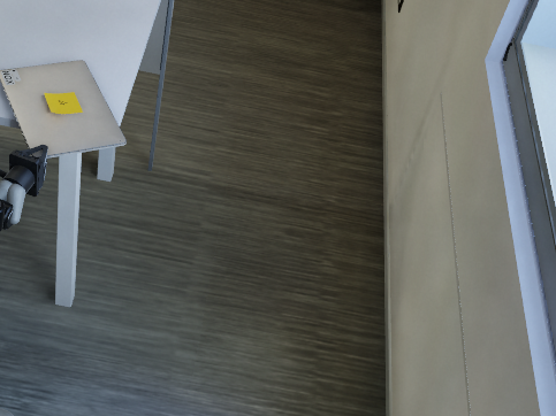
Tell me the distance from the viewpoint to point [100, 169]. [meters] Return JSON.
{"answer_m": 3.19}
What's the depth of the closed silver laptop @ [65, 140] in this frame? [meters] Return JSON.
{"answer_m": 2.05}
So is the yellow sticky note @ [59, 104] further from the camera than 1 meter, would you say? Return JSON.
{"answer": true}
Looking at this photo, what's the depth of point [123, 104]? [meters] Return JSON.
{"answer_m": 2.21}
